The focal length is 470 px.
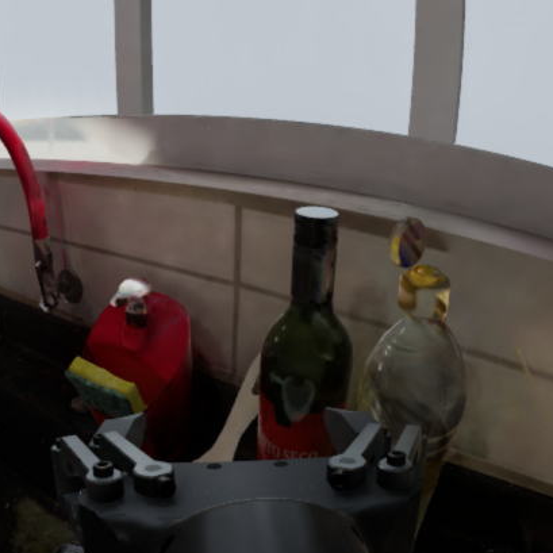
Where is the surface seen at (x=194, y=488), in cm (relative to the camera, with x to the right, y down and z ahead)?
(-2.1, 5.6, 11.5)

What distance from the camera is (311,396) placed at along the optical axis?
0.33 meters

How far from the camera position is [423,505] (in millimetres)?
313

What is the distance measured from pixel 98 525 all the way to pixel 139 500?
0.042 feet

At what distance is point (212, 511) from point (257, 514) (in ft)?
0.03

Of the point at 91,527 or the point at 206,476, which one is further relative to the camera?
the point at 206,476

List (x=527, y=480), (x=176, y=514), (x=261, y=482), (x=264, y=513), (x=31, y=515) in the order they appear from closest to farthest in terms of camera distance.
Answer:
(x=264, y=513), (x=176, y=514), (x=261, y=482), (x=527, y=480), (x=31, y=515)

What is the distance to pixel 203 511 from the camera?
8.5 centimetres

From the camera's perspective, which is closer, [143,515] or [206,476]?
[143,515]

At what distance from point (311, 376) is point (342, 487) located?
21.3 cm

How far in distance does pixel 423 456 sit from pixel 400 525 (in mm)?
54

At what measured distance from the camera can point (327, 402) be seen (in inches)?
13.23

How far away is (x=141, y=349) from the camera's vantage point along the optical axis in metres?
0.45

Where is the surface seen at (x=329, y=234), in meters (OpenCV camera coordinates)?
(0.034, -0.027, 0.307)

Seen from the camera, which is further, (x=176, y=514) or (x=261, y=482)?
(x=261, y=482)

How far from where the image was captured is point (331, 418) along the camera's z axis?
0.21 meters

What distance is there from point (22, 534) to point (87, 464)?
0.52 m

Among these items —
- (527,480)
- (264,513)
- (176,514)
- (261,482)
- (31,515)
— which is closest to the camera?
(264,513)

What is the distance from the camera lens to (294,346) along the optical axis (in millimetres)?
327

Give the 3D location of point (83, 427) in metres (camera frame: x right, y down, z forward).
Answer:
(-0.237, 0.185, 0.527)

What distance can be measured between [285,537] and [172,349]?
0.38 meters

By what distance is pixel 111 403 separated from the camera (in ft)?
1.36

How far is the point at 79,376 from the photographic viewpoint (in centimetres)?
41.6
